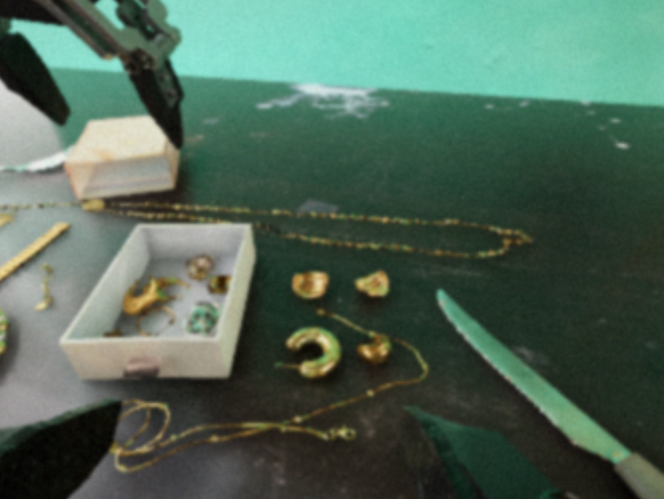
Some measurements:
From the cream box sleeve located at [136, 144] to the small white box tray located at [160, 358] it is 20 cm.
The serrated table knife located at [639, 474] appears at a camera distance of 15 cm.
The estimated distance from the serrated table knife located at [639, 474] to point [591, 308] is 9 cm.
